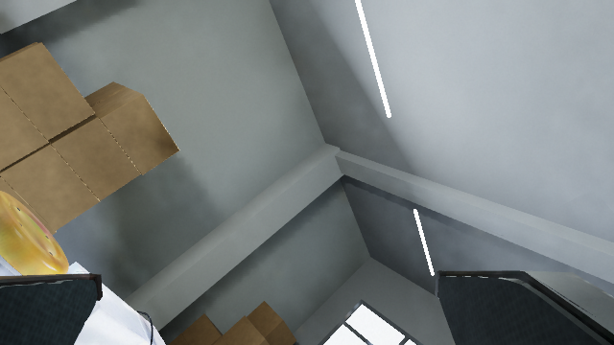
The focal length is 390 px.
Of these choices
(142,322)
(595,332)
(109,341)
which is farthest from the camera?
(142,322)

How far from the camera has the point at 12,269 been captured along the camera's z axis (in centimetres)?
55.5

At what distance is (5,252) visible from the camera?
0.545 m

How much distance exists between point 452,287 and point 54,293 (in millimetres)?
71

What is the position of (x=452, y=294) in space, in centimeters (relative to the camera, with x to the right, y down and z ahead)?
(2.7, 2.3, 7.4)

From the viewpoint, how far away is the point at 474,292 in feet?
0.212

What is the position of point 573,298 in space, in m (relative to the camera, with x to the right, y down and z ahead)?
(0.031, 0.015, 0.045)

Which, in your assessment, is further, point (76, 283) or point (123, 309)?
point (123, 309)

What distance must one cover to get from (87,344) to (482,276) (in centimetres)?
83.5

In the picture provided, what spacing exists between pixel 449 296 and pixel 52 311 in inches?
2.79

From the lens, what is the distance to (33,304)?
61 millimetres

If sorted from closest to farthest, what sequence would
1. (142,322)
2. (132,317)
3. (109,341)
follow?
(109,341), (132,317), (142,322)

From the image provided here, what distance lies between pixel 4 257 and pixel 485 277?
0.668 meters

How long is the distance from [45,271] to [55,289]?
63.9 cm

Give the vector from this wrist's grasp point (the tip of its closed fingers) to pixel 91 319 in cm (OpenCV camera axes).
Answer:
(-37.6, 23.8, 61.0)

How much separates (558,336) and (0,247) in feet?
2.232

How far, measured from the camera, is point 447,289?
76 millimetres

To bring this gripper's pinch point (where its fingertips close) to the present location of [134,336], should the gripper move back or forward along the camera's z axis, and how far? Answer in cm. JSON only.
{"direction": "forward", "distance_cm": 70.7}

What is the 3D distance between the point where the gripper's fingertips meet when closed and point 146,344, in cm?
88.1

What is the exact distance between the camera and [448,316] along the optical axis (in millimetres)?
75

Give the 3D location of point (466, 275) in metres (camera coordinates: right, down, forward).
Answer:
(0.029, 0.019, 0.070)

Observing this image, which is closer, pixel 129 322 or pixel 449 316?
pixel 449 316

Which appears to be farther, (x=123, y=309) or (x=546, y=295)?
(x=123, y=309)

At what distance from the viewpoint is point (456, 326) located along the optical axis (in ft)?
0.235

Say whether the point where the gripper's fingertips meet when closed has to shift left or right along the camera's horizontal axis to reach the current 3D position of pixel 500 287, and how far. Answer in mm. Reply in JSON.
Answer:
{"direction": "right", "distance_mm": 35}

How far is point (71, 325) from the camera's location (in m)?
0.071

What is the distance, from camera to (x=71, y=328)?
0.071 meters
